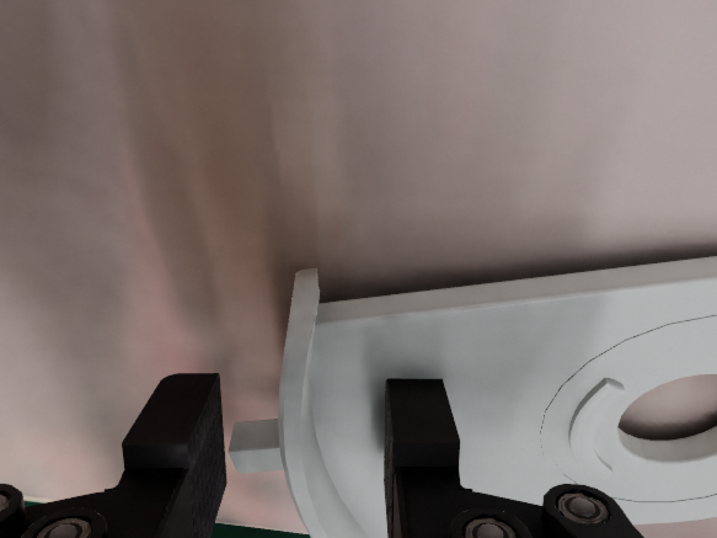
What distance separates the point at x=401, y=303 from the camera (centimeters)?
8.3 centimeters.
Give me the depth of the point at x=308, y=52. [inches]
2.9 inches.
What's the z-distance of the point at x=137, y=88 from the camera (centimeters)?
7.9 centimeters.
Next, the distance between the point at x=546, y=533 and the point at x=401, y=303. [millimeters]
32 millimeters.
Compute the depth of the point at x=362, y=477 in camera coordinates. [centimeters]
10.3 centimeters.
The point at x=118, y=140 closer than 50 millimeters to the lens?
No.
